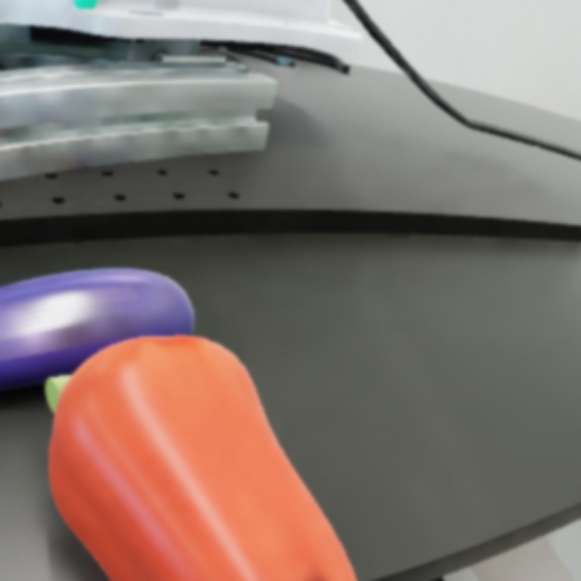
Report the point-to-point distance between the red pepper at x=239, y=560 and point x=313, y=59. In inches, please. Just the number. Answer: 25.9
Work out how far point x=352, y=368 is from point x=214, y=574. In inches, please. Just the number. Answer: 4.9
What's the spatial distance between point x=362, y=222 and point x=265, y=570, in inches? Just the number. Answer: 8.7
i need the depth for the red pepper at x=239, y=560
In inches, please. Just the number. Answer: 3.1
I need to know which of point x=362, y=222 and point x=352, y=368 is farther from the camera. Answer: point x=362, y=222
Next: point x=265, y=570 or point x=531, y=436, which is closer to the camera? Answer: point x=265, y=570
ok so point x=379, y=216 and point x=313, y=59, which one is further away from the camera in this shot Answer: point x=313, y=59
